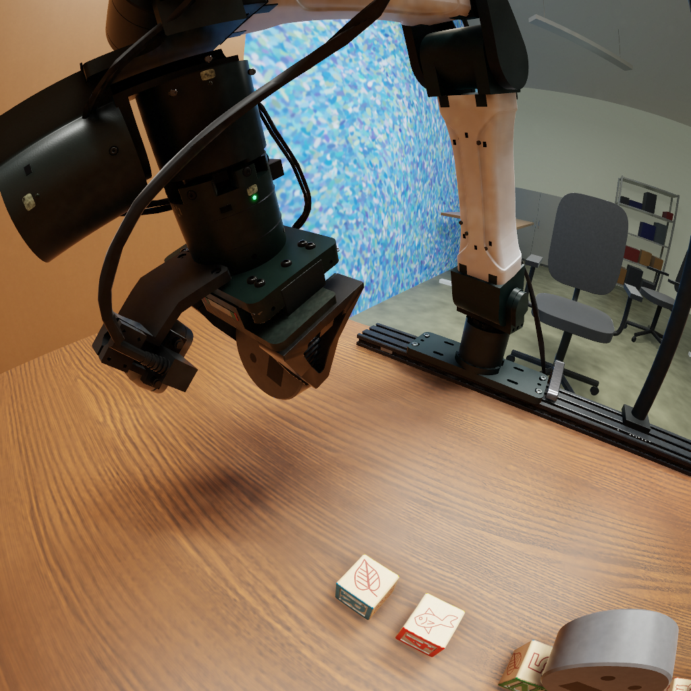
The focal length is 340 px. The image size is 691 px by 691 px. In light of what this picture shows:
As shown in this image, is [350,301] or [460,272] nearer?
[350,301]

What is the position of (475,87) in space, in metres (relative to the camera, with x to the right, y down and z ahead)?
(0.114, -0.227, 0.226)

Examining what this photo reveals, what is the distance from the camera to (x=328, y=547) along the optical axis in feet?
0.765

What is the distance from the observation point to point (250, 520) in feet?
0.819

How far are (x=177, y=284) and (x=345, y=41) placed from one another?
0.445 feet

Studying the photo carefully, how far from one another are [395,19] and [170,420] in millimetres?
440

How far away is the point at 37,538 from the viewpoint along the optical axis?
180 mm

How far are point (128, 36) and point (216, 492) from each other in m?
0.330

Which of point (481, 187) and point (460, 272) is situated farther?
point (460, 272)

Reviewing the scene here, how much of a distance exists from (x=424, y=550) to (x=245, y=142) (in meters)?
0.293

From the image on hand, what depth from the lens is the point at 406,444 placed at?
34.2 centimetres

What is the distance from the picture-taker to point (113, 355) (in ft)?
0.403

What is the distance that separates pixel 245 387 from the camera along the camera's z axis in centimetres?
41.7

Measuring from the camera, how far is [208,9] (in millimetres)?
79

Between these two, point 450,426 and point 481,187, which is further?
point 450,426

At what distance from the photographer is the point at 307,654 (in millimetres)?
155

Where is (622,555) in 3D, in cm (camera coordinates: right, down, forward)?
(25.1, 19.0, 19.6)
